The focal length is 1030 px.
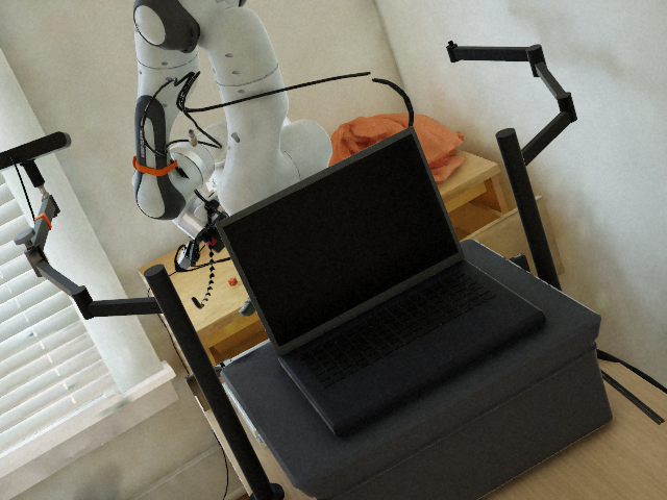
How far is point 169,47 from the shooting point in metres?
1.69

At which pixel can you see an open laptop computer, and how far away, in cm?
(357, 320), 164.0 cm

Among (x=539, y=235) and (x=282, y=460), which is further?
(x=539, y=235)

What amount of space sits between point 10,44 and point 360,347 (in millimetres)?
1258

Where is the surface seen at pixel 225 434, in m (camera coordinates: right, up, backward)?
(-0.166, -0.285, -1.585)

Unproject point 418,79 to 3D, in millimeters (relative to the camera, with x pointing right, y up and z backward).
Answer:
(224, 449, -2710)

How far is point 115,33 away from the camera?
7.994 ft

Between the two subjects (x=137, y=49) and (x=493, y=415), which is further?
(x=137, y=49)

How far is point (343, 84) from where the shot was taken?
8.976 feet

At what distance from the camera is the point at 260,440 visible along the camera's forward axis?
179.5 centimetres

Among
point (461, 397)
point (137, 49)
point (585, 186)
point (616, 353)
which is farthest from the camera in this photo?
point (616, 353)

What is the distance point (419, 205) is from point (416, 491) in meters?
0.46

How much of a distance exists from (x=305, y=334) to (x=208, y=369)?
177 millimetres

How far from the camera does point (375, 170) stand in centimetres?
161.3

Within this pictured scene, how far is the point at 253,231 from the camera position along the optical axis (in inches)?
61.86

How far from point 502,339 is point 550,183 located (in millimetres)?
941

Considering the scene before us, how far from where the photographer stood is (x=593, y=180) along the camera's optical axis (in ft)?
7.06

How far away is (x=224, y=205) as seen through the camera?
1780mm
